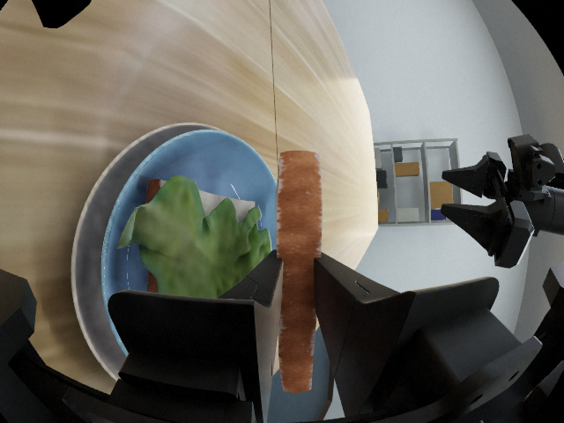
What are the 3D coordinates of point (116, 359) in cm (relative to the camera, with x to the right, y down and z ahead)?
(-9.7, 8.7, 9.7)

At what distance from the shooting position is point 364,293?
2.40 inches

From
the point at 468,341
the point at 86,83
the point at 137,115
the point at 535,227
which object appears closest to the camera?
the point at 468,341

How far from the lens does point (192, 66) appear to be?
0.17m

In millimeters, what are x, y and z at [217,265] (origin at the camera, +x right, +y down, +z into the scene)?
(-44, 36, 154)

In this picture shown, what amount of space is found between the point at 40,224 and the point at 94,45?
4.50 inches

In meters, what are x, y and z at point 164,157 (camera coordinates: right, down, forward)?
(-0.072, -0.033, 0.131)

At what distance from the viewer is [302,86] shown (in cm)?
42.1

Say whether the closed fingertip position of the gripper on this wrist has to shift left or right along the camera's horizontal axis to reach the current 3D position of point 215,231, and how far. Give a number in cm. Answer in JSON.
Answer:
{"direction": "left", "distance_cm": 5.1}

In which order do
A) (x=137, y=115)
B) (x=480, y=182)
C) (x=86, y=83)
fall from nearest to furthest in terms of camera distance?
(x=86, y=83) → (x=137, y=115) → (x=480, y=182)

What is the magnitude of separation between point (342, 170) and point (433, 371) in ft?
2.29

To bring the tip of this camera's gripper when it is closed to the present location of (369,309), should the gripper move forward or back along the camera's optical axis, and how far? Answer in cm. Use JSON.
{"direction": "back", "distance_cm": 6.0}

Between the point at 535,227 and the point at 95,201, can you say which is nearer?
the point at 95,201

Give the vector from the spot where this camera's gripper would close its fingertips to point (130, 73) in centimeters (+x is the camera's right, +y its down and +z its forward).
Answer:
(-11.0, -11.9, 1.3)

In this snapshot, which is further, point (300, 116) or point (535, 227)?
point (300, 116)

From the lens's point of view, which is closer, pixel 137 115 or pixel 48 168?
pixel 48 168

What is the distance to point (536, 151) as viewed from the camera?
5.22 inches

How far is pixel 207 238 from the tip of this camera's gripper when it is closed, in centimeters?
6.7

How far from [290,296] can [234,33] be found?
0.29 meters

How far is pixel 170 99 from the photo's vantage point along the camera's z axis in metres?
0.16

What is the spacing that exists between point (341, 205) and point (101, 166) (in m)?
0.61

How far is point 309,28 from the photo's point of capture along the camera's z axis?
0.51 metres

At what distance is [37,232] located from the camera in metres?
0.07

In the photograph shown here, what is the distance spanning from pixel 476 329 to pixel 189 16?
0.28m

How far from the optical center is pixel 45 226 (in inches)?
3.15

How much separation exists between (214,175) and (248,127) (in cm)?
9.2

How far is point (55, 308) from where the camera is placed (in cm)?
7.9
